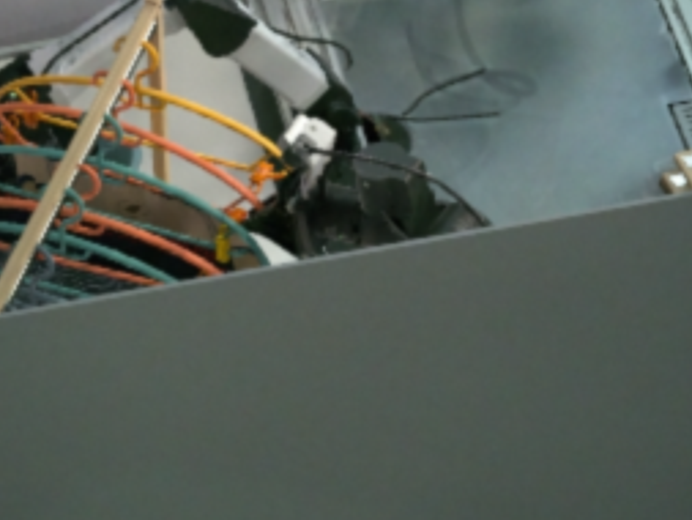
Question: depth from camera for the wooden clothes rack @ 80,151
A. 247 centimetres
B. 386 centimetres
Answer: B.

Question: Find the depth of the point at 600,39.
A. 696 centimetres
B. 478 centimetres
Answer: B.

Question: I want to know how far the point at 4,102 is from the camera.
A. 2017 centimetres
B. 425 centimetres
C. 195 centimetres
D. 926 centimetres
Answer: B.

